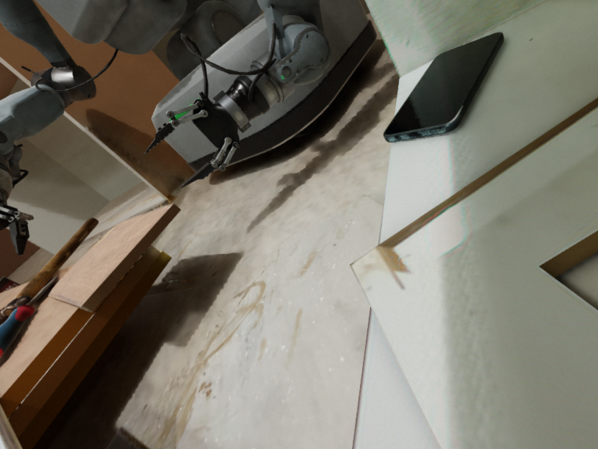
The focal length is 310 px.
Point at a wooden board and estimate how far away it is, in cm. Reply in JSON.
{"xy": [83, 294], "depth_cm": 38.9}
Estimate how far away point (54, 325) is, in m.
0.421
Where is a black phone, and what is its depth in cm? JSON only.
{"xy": [461, 63], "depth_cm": 33.1}
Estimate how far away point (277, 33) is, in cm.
48.8
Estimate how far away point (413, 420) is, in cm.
13.9
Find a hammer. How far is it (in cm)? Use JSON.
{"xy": [1, 314], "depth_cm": 58.3}
